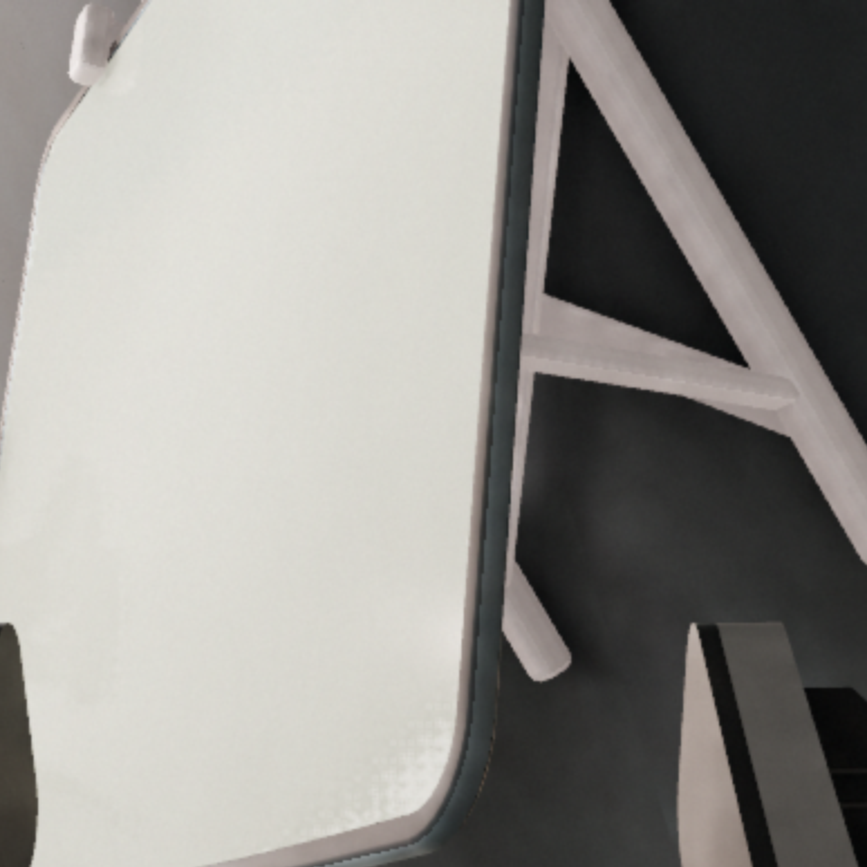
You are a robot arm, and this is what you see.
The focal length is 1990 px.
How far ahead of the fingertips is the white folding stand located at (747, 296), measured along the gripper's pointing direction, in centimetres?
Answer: Roughly 24.9 centimetres.
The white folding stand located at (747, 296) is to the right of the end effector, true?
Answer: Yep
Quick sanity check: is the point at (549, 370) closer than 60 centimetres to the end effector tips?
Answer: Yep
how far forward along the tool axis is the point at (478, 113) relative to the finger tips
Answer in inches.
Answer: That'd be 5.8 inches.
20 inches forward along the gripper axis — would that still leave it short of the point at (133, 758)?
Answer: Nope
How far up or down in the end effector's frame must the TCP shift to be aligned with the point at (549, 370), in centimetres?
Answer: The up/down offset of the point at (549, 370) from the tool axis, in the end effector's frame, is 6.6 centimetres down.
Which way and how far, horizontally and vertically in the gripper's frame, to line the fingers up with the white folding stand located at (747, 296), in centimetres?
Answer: It's 6.7 centimetres to the right and 6.0 centimetres down.
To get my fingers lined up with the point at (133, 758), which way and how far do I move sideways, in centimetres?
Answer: Close to 5.2 centimetres to the left.
